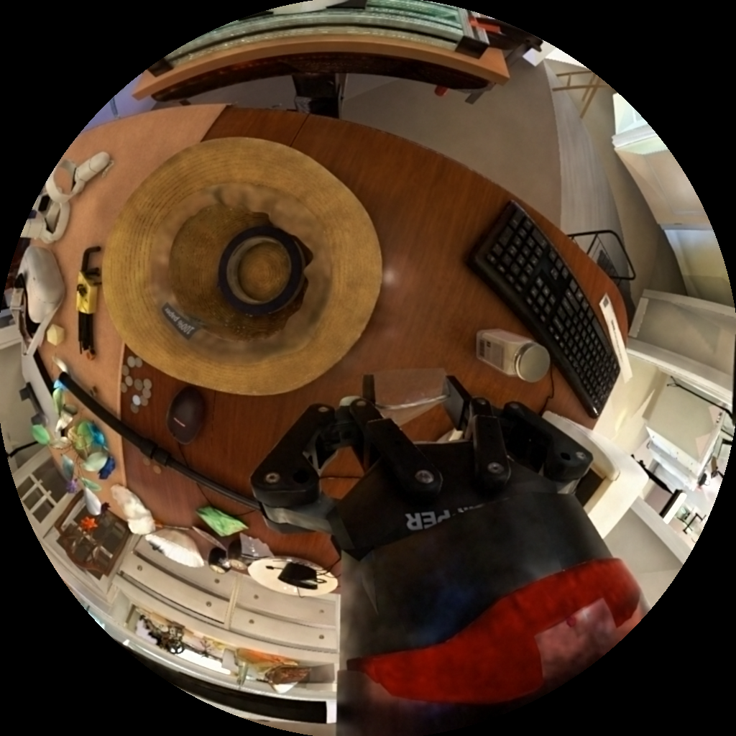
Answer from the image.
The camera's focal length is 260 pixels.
I'd like to know which is nearer the camera: the pepper jar @ [496, 342] or the straw hat @ [202, 348].
1) the pepper jar
2) the straw hat
2) the straw hat
I'd like to know which is nearer the camera: the spot at pixel [315, 476] or the blue tape roll @ [233, 292].
1) the blue tape roll @ [233, 292]
2) the spot at pixel [315, 476]
2) the spot at pixel [315, 476]
I'd like to know which is nearer the camera: the black keyboard @ [505, 244] or the long black rod @ [148, 445].
1) the long black rod
2) the black keyboard
2) the black keyboard
